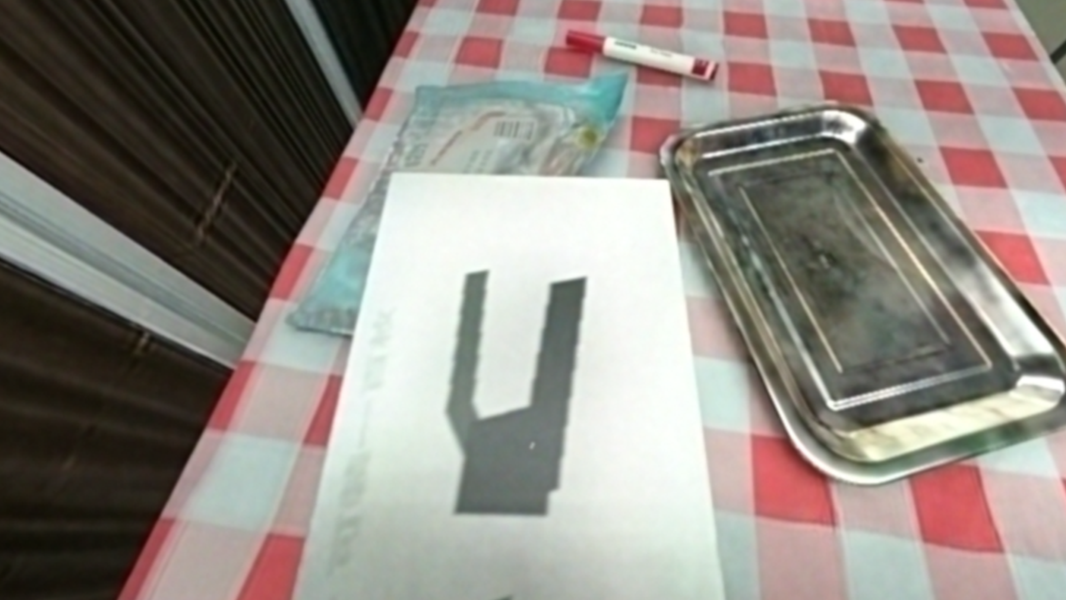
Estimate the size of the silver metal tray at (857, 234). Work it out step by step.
Actual span ~ 25.8 cm
Opposite edges: (797, 106), (963, 460)
Span in pixels = sqrt((963 - 797)**2 + (460 - 106)**2) = 391 px
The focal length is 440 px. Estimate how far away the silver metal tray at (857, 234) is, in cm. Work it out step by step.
Depth = focal length * actual span / span in pixels = 440 * 25.8 / 391 = 29.0 cm
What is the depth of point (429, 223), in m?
0.095
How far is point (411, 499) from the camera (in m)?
0.069
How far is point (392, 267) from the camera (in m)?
0.089
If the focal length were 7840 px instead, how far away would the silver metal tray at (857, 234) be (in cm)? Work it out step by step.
Depth = focal length * actual span / span in pixels = 7840 * 25.8 / 391 = 517.3 cm
